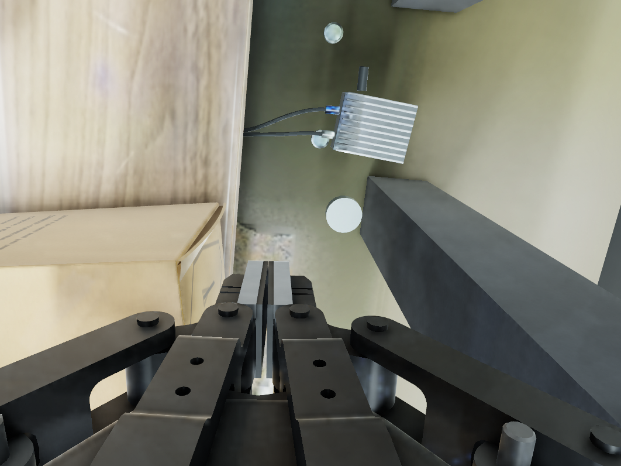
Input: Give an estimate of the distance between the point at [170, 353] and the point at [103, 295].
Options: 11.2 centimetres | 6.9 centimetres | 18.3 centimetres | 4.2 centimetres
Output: 6.9 centimetres
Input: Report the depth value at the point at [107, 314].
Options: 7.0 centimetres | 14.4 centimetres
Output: 14.4 centimetres
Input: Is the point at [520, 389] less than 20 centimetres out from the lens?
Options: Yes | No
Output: Yes
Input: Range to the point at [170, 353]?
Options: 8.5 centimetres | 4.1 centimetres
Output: 8.5 centimetres
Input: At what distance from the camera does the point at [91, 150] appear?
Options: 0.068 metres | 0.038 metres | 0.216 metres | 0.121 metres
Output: 0.216 metres
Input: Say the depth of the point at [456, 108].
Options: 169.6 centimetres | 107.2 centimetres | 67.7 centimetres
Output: 107.2 centimetres
